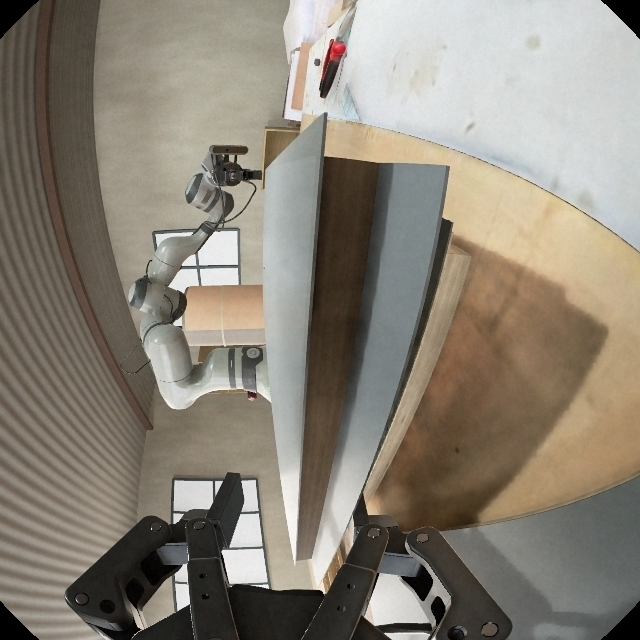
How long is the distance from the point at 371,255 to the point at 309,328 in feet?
0.092

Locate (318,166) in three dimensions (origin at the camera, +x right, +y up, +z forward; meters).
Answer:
(0.000, 0.038, 0.066)

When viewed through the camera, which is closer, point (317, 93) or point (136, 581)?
point (136, 581)

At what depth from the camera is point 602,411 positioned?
6.7 cm

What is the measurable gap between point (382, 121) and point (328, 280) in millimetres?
235

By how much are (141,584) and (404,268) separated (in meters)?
0.141

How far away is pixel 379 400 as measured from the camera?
0.080 meters

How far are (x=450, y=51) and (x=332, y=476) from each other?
0.872 feet

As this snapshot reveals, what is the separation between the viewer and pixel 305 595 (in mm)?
64

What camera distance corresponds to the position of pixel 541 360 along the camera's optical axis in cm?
9.9

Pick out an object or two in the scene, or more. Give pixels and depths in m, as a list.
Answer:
- grey board (383, 334): 0.077 m

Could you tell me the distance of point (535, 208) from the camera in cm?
9.6

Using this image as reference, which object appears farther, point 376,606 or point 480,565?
point 376,606

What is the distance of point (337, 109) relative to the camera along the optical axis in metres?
0.365

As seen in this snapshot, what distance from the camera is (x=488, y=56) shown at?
0.093 metres

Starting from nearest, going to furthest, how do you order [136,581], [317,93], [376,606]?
1. [136,581]
2. [376,606]
3. [317,93]

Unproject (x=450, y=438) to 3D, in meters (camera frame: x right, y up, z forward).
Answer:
(0.082, -0.075, 0.162)

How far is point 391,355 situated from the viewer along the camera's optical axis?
73 millimetres
